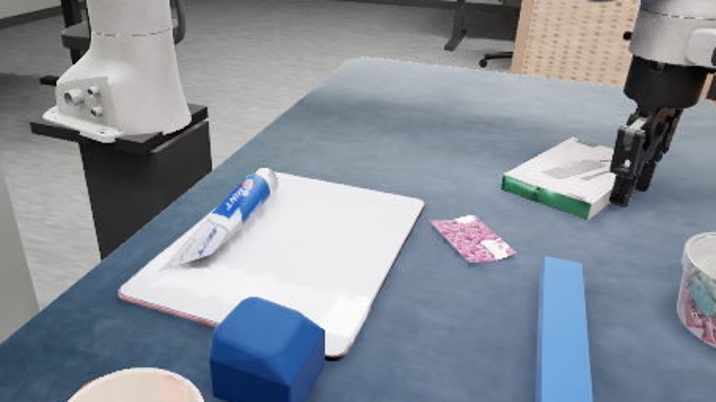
Checking: how far is point 614,38 from my camera right now?
1.464 m.

Is point 526,35 set back farther from the camera than point 98,96? Return a boolean.
True

Which sits further from the lens, the long blue block @ 561,277 or point 24,277?
Point 24,277.

is point 49,280 closer than 0.8 m to the camera
Return a boolean.
False

Checking: how far is point 123,30 from my camera right now?
0.776 m.

Find the distance between point 79,76 and point 614,38.
1.210 m.

How far into the scene is point 79,76, counting from the camera?
0.824 m.

Could you work out the distance between point 526,35 and the long blue block @ 561,277?
1.221 m.

